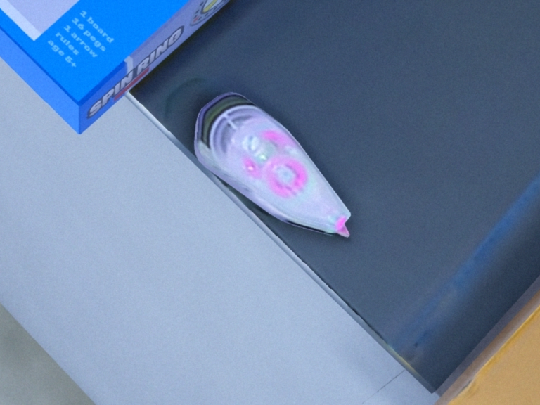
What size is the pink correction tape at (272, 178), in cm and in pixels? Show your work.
Actual size ≈ 9.8 cm
Edge pixels: (199, 113), (347, 220)
Size in pixels = √((347 - 199)² + (220 - 113)²) = 183 px
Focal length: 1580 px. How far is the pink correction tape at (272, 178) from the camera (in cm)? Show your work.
Distance from the camera = focal length × actual size / size in pixels = 1580 × 9.8 / 183 = 84.6 cm
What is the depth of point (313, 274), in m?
0.852
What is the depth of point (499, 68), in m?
0.898
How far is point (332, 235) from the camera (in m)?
0.852
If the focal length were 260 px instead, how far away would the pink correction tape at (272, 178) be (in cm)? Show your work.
Distance from the camera = focal length × actual size / size in pixels = 260 × 9.8 / 183 = 13.9 cm
